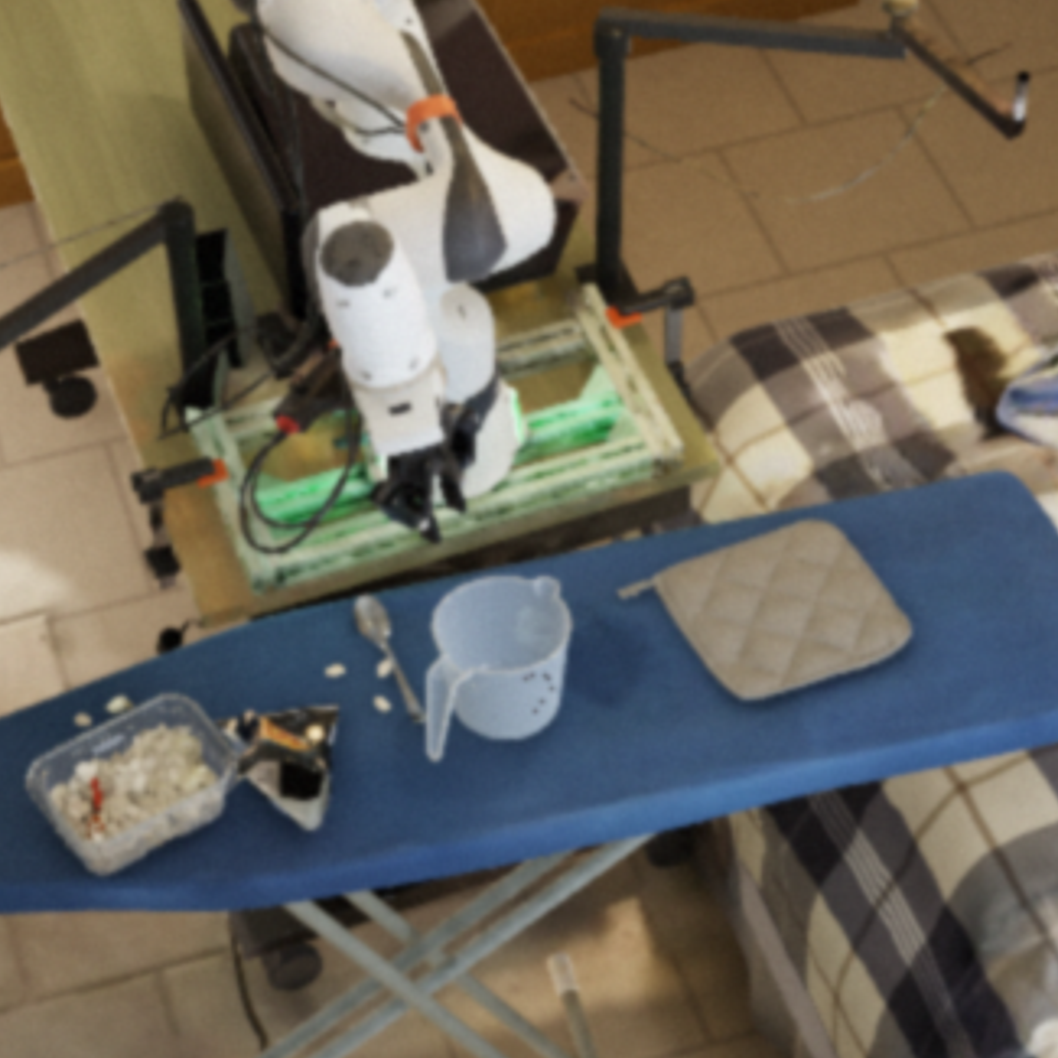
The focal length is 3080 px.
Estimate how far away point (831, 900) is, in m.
3.340
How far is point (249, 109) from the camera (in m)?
3.610
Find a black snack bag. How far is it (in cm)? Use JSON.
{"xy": [297, 779], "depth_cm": 303.2}
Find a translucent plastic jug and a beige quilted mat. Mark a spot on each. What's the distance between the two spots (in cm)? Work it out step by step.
Translucent plastic jug: at (476, 646), depth: about 310.0 cm
Beige quilted mat: at (799, 636), depth: about 311.7 cm
Offset across the image: about 32.7 cm
Depth offset = 311.7 - 310.0 = 1.7 cm
Straight-line distance = sqrt(offset across the image^2 + depth offset^2) = sqrt(32.7^2 + 1.7^2) = 32.7 cm
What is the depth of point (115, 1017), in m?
3.913
